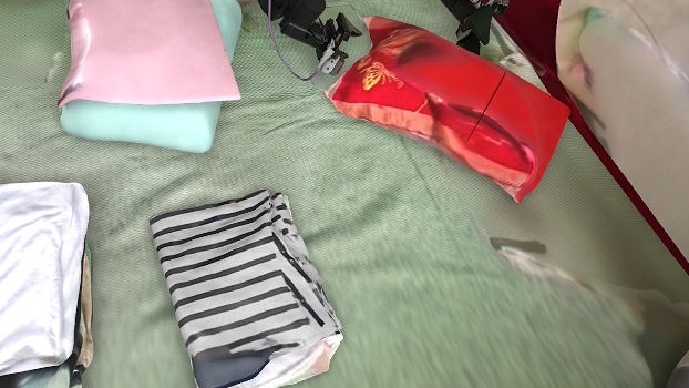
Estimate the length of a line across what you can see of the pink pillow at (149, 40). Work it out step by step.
Physical size ~ 30.0 cm
Opposite edges: (70, 42), (222, 39)
Size in pixels = sqrt((222 - 70)**2 + (42 - 39)**2) = 152 px
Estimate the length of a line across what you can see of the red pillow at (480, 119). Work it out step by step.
Physical size ~ 52.7 cm
Opposite edges: (361, 58), (551, 156)
Size in pixels = sqrt((551 - 361)**2 + (156 - 58)**2) = 214 px
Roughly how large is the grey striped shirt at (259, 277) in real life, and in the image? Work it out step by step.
Physical size ~ 25.8 cm
Opposite edges: (174, 306), (310, 261)
Size in pixels = sqrt((310 - 174)**2 + (306 - 261)**2) = 143 px
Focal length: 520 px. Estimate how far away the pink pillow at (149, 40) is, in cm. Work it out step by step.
Distance from the camera = focal length * physical size / size in pixels = 520 * 30.0 / 152 = 102.6 cm
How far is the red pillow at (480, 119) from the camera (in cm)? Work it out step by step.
Distance from the camera = focal length * physical size / size in pixels = 520 * 52.7 / 214 = 128.1 cm
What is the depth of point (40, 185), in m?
0.853
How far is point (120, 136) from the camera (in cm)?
102.3
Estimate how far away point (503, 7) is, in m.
1.426
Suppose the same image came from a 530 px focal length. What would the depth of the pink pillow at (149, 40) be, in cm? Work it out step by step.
Distance from the camera = focal length * physical size / size in pixels = 530 * 30.0 / 152 = 104.6 cm
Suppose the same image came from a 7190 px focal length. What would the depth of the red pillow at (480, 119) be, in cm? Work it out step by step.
Distance from the camera = focal length * physical size / size in pixels = 7190 * 52.7 / 214 = 1770.6 cm
